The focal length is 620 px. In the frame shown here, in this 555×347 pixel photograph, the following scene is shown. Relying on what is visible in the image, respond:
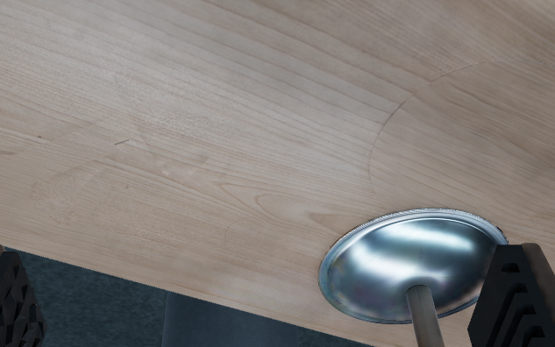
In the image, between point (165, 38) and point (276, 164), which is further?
point (276, 164)

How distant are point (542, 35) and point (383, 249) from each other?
181mm

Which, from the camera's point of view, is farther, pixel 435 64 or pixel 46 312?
pixel 46 312

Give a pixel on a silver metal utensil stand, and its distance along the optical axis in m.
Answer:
(401, 253), 0.445 m

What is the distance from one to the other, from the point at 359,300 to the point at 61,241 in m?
0.229

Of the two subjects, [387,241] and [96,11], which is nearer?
[96,11]

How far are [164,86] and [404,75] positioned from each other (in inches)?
5.39

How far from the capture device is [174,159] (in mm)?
392

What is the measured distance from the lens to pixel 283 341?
0.753 metres

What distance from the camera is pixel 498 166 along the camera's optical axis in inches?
16.04

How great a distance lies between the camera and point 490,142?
0.392 m

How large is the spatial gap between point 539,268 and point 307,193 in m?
0.320

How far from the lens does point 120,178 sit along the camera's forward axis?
40.2 centimetres

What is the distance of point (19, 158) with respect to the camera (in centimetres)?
38.7

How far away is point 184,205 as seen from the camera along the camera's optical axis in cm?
42.3

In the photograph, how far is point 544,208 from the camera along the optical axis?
439 mm

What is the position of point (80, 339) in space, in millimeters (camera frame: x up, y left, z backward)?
(-458, 544, -1701)

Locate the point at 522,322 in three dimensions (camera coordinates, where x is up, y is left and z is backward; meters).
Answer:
(-0.022, -0.037, -0.093)
